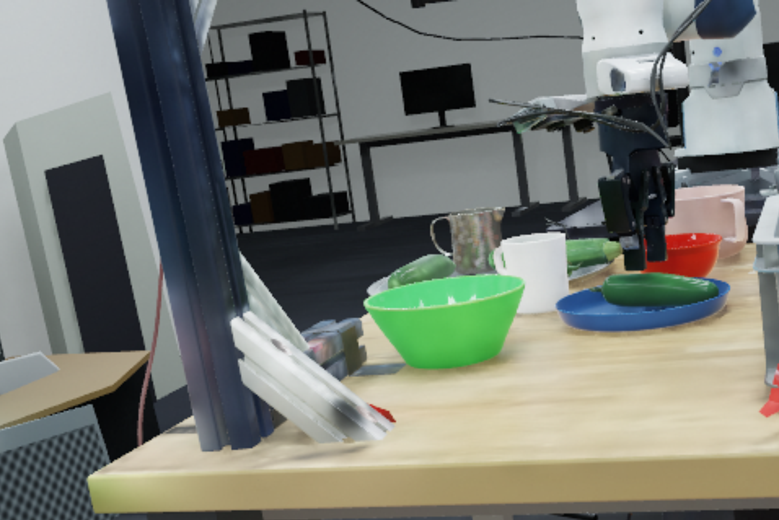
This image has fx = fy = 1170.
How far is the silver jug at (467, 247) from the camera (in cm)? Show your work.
Physical size ≈ 8.7 cm
Edge pixels: (467, 210), (467, 273)
Size in the image = 273 − 210 = 63 px
Distance = focal length × physical size ÷ size in the image = 1170 × 8.7 ÷ 63 = 161.6 cm
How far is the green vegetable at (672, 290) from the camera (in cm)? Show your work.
Physical size ≈ 13.8 cm
Edge pixels: (590, 290), (718, 290)
Size in the image = 718 − 590 = 128 px
Distance = focal length × physical size ÷ size in the image = 1170 × 13.8 ÷ 128 = 126.1 cm
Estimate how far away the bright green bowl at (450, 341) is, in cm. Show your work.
Physical size ≈ 12.6 cm
Edge pixels: (381, 331), (514, 314)
Size in the image = √((514 − 381)² + (331 − 314)²) = 134 px
Distance = focal length × physical size ÷ size in the image = 1170 × 12.6 ÷ 134 = 110.0 cm
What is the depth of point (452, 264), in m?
1.596
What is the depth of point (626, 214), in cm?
117.4
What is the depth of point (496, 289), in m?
1.181
